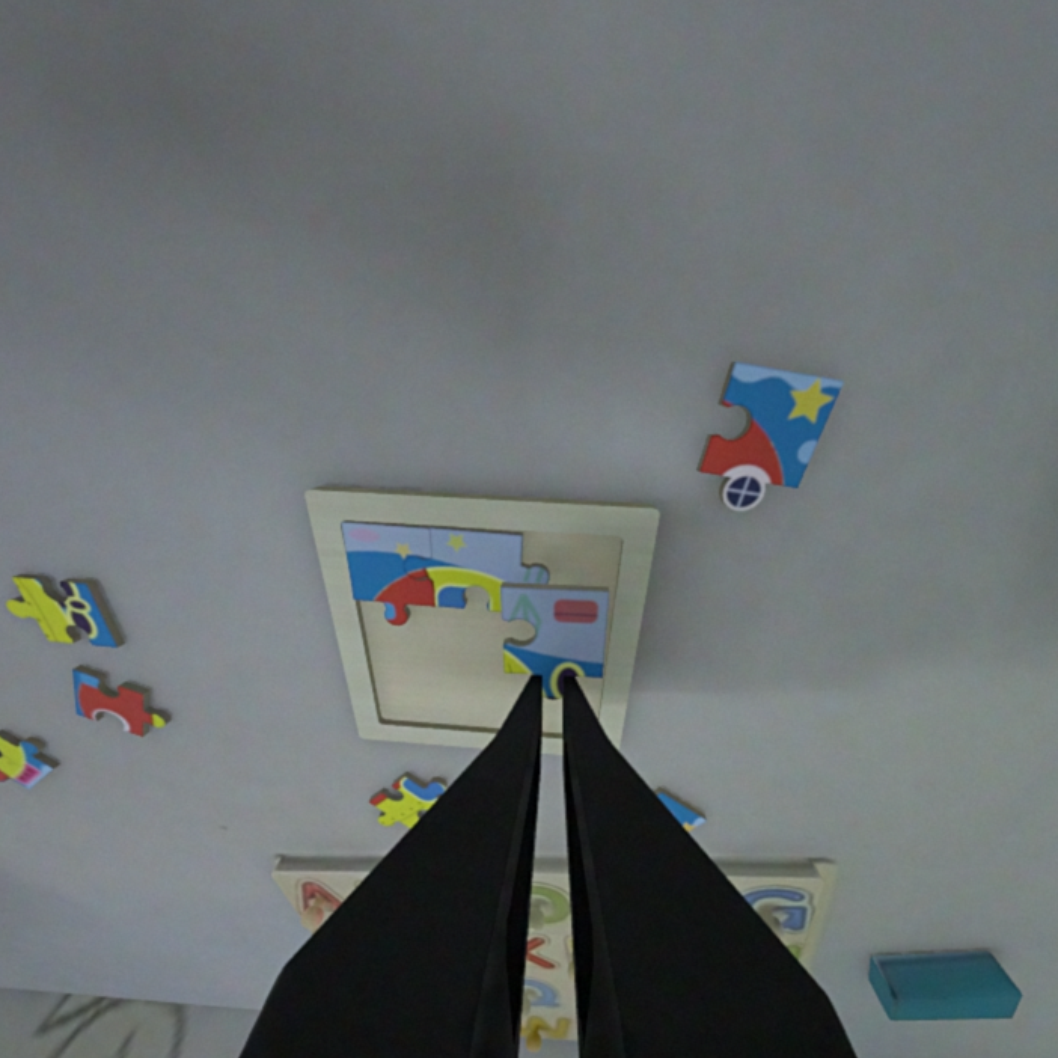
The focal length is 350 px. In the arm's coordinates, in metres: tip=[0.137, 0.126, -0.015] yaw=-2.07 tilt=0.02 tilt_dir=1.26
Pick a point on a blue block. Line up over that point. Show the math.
Blue block: pixel (959, 983)
Where the gripper would land: (554, 645)
Error right in the image ≈ 0.212 m
Error up in the image ≈ -0.199 m
Image right, in the arm's axes = (cos(yaw), sin(yaw)) = (cos(-2.07), sin(-2.07)) = (-0.479, -0.878)
Image up, in the arm's axes = (-sin(yaw), cos(yaw)) = (0.878, -0.479)
Move = error right · image right + error up · image up = 0.212 · (-0.479, -0.878) + (-0.199) · (0.878, -0.479) = (-0.276, -0.091) m
Target = tip + move = (0.137, 0.126) + (-0.276, -0.091) = (-0.139, 0.035) m
Length of the move = √((-0.276)² + (-0.091)²) = 0.291 m
Lined up to begin with (within 0.02 m)? 0.291 ≥ 0.02, so no
